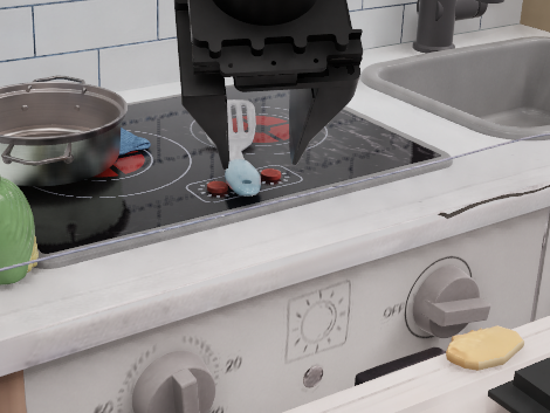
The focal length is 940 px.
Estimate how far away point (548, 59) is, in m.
0.852
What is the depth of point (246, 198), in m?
0.525
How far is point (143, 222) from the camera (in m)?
0.495
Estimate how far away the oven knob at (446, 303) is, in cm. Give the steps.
Physical size ≈ 4.3 cm
Edges: (415, 323), (477, 284)
Size in the image = √((477 - 415)² + (323 - 284)²) = 73 px
Depth = focal length × physical size / size in the image = 940 × 4.3 / 73 = 55.4 cm
